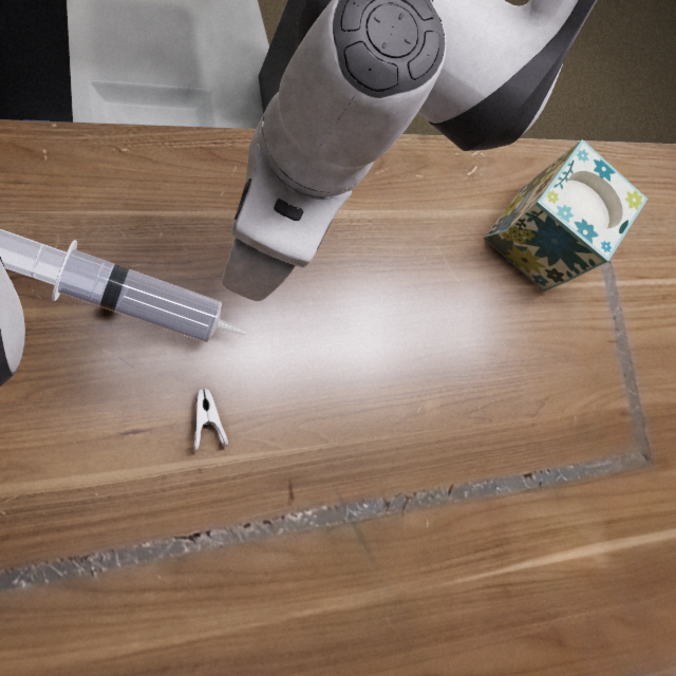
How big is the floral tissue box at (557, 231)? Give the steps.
Actual span ≈ 16.6 cm
Edge pixels: (522, 272), (614, 169)
Span in the image = sqrt((614 - 522)^2 + (272 - 169)^2) = 138 px
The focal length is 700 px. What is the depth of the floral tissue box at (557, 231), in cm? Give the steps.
Depth = focal length * actual span / span in the image = 700 * 16.6 / 138 = 84.2 cm
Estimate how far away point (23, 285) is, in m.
0.719
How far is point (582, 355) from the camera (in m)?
0.929
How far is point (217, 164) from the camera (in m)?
0.816
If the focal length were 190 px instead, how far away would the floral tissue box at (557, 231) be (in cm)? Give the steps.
Depth = focal length * actual span / span in the image = 190 * 16.6 / 138 = 22.9 cm
